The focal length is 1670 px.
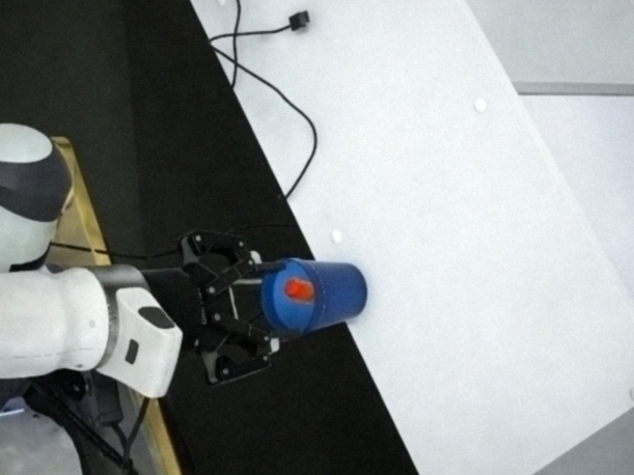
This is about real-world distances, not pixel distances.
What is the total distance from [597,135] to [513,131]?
0.345 ft

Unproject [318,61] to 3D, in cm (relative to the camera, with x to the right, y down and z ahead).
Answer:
(0.1, -17.7, 168.2)

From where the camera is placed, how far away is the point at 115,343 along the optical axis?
1400 millimetres

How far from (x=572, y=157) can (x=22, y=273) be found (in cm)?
50.8

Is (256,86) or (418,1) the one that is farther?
(256,86)

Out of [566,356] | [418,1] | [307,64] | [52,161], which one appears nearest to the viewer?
[52,161]

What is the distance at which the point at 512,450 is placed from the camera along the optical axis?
5.038ft

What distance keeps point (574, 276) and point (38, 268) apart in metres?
0.467

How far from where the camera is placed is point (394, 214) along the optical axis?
1.621 meters

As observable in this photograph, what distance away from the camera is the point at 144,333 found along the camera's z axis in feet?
4.541

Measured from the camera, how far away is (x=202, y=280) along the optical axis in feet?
4.922

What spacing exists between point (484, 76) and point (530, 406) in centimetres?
30.4

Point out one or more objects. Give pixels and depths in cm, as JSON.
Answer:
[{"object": "black usb cable", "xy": [295, 20], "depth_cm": 168.4}]

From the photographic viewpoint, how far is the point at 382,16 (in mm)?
1618

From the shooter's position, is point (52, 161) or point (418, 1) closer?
point (52, 161)

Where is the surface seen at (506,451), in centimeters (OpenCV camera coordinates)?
(17.5, 19.7, 154.0)

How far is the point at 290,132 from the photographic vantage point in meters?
1.716

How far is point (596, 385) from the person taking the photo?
57.71 inches
